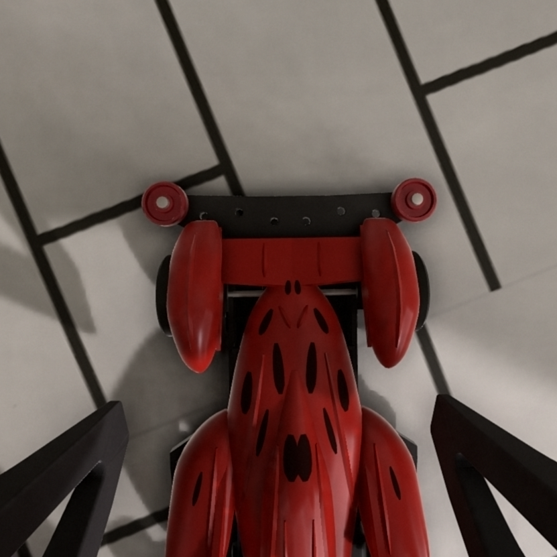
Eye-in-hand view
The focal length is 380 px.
Check which of the red toy car at (279, 412) and the point at (129, 347) is farther from the camera. Answer: The point at (129, 347).
The point at (269, 473) further away than the point at (29, 47)? Answer: No.
Tell me the distance from the camera to the point at (250, 228). Answer: Approximately 0.119m.
The point at (521, 359) is how far from the camera? Answer: Approximately 0.128m.
How far away from the viewer does the point at (34, 109) sit? Answer: Approximately 0.125m.
Determine whether the point at (415, 36) is located at a distance greater than 0.23m from the camera. Answer: No.
